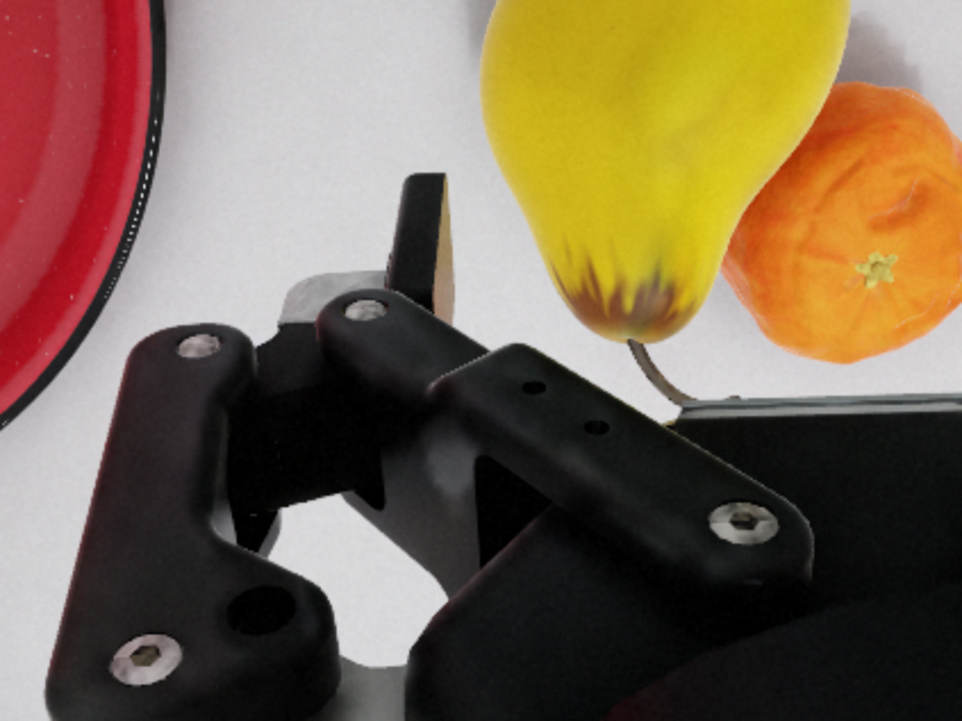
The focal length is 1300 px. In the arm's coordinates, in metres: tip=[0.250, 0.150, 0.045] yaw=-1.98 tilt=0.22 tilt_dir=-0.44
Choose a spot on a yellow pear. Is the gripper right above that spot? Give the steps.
Yellow pear: at (649, 105)
Where the gripper would land: (695, 140)
Gap right in the image ~ -0.008 m
Gap up in the image ~ 0.006 m
Image right, in the arm's axes = (cos(yaw), sin(yaw)) = (cos(-1.98), sin(-1.98)) = (-0.398, -0.917)
Image up, in the arm's axes = (-sin(yaw), cos(yaw)) = (0.917, -0.398)
Move = gap right * image right + gap up * image up = -0.008 * (-0.398, -0.917) + 0.006 * (0.917, -0.398) = (0.009, 0.005) m
Goal = tip + move = (0.250, 0.150) + (0.009, 0.005) = (0.259, 0.155) m
Length of the move = sqrt(0.009**2 + 0.005**2) = 0.010 m
Lined up (within 0.02 m)? 0.010 < 0.02, so yes
